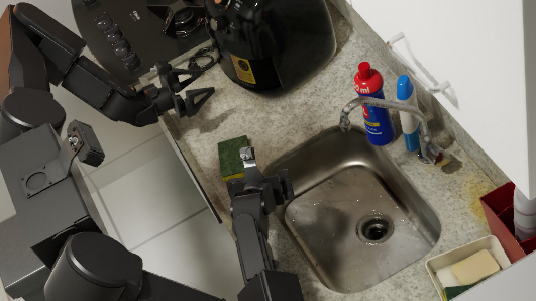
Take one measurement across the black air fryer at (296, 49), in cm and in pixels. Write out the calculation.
Real size ≈ 28.2 cm
Edges: (226, 49), (335, 49)
Size in the image = 335 − 226 = 109 px
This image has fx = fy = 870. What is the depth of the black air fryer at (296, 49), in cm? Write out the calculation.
Depth = focal length × real size / size in the image = 870 × 28.2 / 109 = 225.1 cm
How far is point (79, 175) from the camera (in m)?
1.62
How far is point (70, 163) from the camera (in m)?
1.49
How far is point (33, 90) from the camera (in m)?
1.70
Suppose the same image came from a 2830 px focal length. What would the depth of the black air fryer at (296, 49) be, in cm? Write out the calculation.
Depth = focal length × real size / size in the image = 2830 × 28.2 / 109 = 732.2 cm
